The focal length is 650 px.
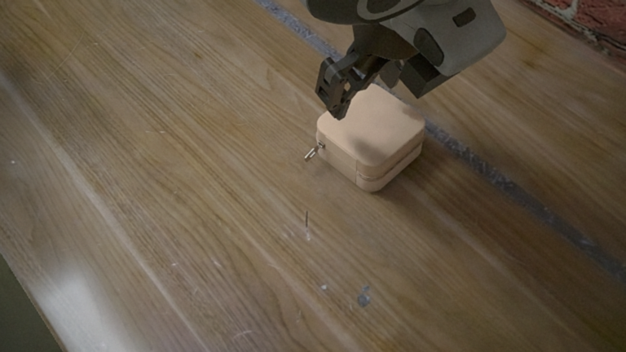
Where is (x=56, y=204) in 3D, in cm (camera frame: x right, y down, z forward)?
(-29.2, 3.2, 73.9)

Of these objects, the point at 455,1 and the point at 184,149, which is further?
the point at 184,149

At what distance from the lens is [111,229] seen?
717 millimetres

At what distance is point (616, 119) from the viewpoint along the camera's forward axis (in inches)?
31.05

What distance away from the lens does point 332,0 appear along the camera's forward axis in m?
0.403

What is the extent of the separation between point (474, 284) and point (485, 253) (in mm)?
39

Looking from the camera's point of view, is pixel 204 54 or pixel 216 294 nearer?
pixel 216 294

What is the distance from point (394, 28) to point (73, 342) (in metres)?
0.432

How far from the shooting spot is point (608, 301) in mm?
651

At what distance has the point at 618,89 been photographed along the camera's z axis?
81.7cm

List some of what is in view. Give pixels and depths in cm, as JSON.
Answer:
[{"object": "pink jewelry box", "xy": [383, 124], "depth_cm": 72.7}]

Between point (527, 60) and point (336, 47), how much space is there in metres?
0.253

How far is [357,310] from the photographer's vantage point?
2.145 ft

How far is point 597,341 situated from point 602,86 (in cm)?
34.6

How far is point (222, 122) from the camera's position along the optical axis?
0.803 meters

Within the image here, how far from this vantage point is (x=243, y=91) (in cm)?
83.3

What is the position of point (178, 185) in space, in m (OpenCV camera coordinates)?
(-0.156, 0.011, 0.750)

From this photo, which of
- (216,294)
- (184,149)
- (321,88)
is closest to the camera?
(321,88)
